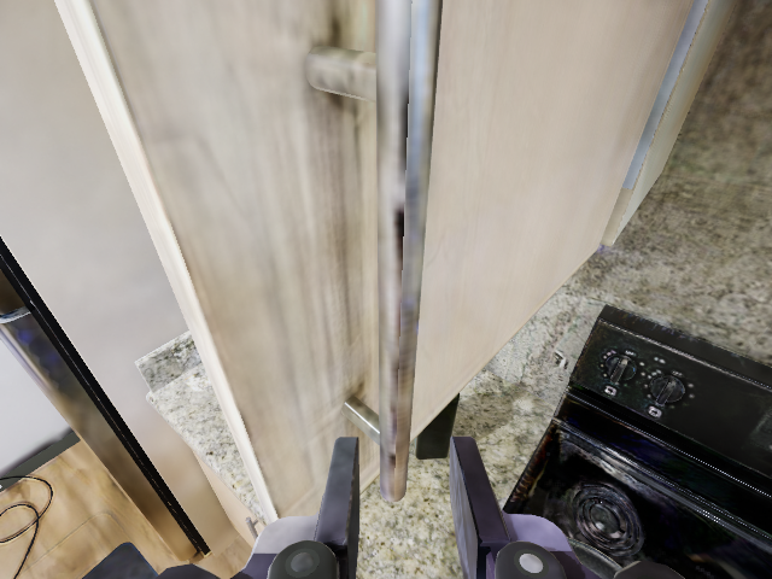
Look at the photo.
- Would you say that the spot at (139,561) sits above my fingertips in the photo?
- No.
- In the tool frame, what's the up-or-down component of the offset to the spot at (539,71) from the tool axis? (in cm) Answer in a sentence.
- In the tool frame, the up-or-down offset from the tool line to the spot at (539,71) is 13.0 cm up.
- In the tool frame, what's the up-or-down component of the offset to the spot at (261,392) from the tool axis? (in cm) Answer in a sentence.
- In the tool frame, the up-or-down offset from the tool line to the spot at (261,392) is 1.7 cm up.
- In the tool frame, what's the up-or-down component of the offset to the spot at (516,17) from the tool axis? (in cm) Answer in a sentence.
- In the tool frame, the up-or-down offset from the tool line to the spot at (516,17) is 13.9 cm up.
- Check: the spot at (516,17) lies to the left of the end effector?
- No.
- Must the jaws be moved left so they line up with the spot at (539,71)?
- No.
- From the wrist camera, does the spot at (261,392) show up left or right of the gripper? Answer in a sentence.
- Relative to the gripper, the spot at (261,392) is on the left.
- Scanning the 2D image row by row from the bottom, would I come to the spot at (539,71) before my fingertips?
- No.
